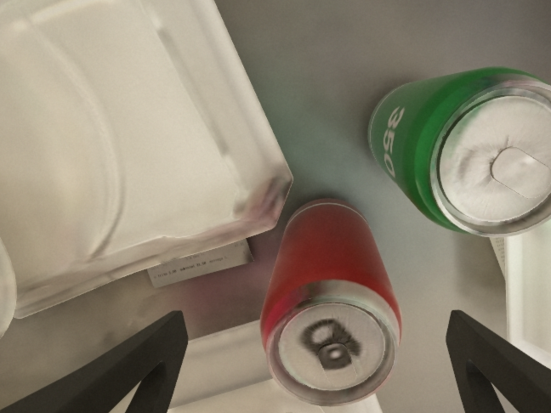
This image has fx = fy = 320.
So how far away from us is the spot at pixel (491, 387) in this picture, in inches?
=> 3.3 inches.
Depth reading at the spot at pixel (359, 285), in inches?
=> 5.0 inches.
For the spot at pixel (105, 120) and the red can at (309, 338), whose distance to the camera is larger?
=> The spot at pixel (105, 120).
